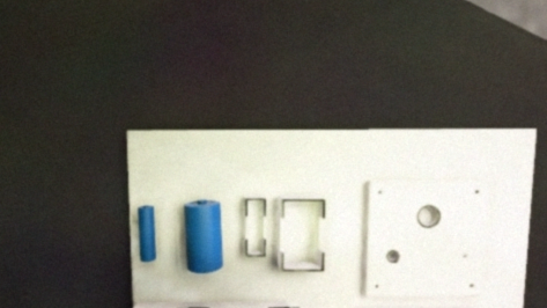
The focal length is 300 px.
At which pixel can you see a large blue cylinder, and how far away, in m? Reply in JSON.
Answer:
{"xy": [206, 253], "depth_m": 0.242}

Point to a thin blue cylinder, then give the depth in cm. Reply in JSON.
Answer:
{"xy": [147, 237], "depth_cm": 25.4}

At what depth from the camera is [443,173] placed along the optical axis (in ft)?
0.99

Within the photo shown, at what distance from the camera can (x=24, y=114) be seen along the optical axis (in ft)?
0.85

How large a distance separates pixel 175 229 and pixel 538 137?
36.1 cm

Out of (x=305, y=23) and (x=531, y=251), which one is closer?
(x=305, y=23)

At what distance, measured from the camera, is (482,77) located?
312 mm

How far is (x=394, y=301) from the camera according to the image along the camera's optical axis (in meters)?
0.30

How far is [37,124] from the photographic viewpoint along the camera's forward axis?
260 millimetres

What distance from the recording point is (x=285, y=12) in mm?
288

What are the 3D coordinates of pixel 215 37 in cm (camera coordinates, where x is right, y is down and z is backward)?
(-5.6, -10.7, -28.0)

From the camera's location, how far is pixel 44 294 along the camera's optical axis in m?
0.26

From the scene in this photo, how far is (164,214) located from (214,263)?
68mm

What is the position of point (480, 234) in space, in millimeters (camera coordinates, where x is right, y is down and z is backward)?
(191, 77, -297)

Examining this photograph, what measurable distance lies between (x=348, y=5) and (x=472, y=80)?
13.8cm

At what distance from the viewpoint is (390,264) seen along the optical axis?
28.7 centimetres

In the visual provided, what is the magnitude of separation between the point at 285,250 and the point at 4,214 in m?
0.27

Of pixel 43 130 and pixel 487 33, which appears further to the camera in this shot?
pixel 487 33
